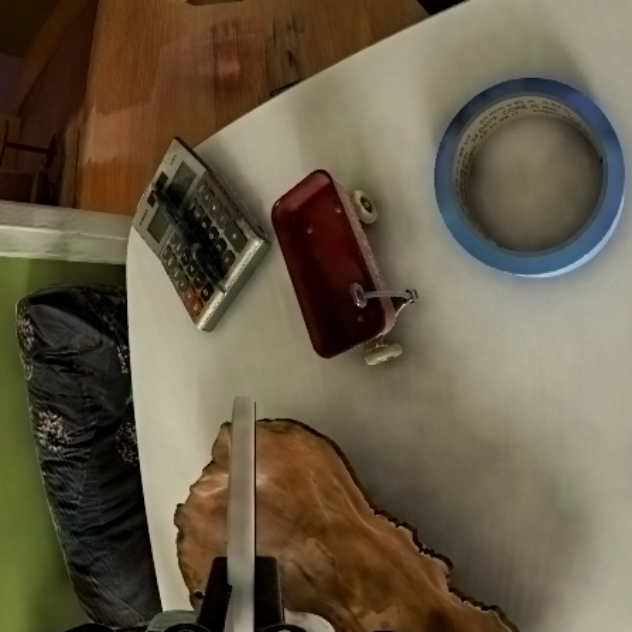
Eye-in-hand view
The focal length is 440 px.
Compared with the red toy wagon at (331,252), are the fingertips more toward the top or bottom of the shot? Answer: bottom
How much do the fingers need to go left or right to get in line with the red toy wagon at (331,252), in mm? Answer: 44 to the right
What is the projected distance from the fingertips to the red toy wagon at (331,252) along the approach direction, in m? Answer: 0.128
